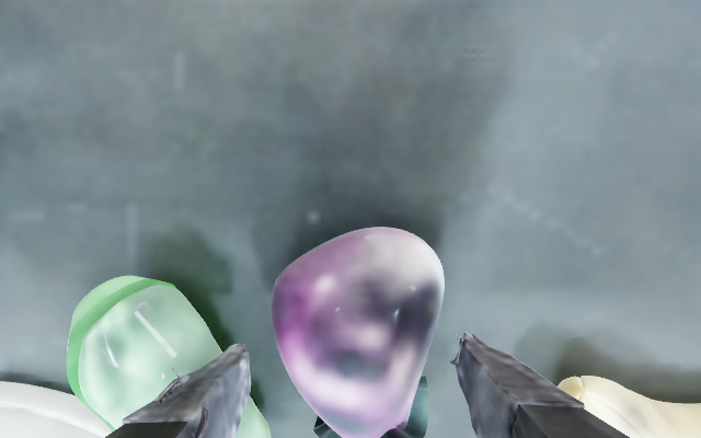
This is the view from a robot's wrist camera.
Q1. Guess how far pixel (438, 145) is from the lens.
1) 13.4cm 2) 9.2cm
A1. 2)

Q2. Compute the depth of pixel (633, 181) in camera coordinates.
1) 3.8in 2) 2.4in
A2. 1)

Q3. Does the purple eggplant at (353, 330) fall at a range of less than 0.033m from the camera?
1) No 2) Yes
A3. 1)

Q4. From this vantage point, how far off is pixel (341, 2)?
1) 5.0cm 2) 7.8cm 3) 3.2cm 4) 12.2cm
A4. 2)

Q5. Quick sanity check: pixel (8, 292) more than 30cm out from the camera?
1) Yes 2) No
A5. 2)

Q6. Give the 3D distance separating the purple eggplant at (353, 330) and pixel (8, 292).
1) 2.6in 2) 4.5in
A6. 2)

